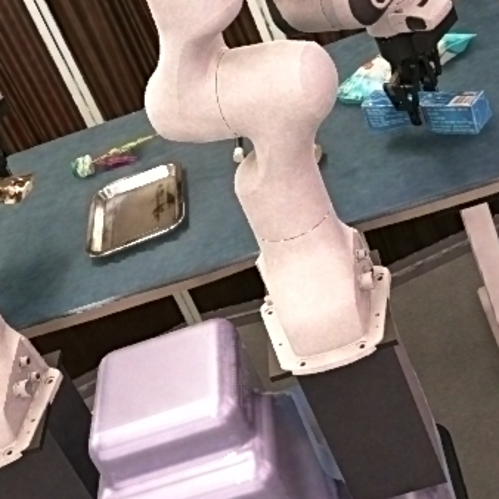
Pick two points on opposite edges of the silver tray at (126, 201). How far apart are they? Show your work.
Actual size ≈ 17.9 cm
Edge pixels: (88, 227), (182, 191)
Size in pixels = sqrt((182 - 88)^2 + (227 - 191)^2) = 101 px
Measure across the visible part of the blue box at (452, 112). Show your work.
Actual size ≈ 10.0 cm
Edge pixels: (423, 113), (489, 111)
Size in pixels = sqrt((489 - 423)^2 + (113 - 111)^2) = 66 px
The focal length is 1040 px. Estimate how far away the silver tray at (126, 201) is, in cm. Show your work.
Distance = focal length * actual size / size in pixels = 1040 * 17.9 / 101 = 184.3 cm
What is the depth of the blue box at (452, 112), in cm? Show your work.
Distance = focal length * actual size / size in pixels = 1040 * 10.0 / 66 = 157.6 cm
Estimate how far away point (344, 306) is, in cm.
130.8
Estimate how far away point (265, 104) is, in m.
1.22
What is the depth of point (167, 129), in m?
1.30
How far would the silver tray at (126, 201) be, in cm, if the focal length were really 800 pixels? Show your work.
Distance = focal length * actual size / size in pixels = 800 * 17.9 / 101 = 141.8 cm
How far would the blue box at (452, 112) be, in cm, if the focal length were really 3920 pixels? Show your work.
Distance = focal length * actual size / size in pixels = 3920 * 10.0 / 66 = 593.9 cm
